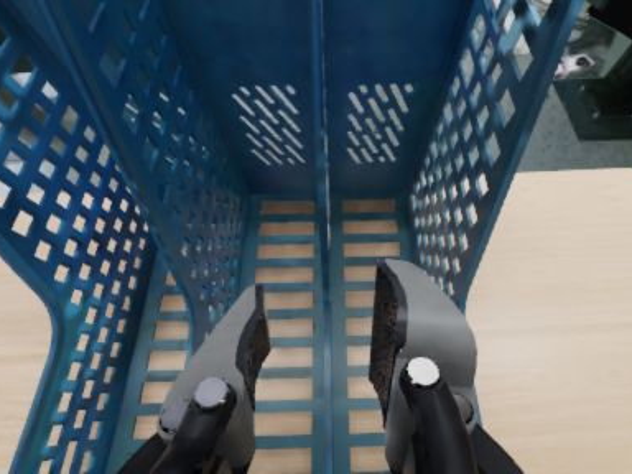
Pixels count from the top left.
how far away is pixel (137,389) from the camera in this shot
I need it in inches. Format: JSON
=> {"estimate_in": 11.1}
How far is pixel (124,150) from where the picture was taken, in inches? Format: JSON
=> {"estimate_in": 5.7}
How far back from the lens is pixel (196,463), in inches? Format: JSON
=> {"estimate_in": 2.7}
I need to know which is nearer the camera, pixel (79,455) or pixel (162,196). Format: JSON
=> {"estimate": "pixel (79,455)"}
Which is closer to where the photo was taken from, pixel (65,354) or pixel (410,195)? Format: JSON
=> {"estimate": "pixel (65,354)"}
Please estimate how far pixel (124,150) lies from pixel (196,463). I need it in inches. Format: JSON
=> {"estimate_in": 4.9}
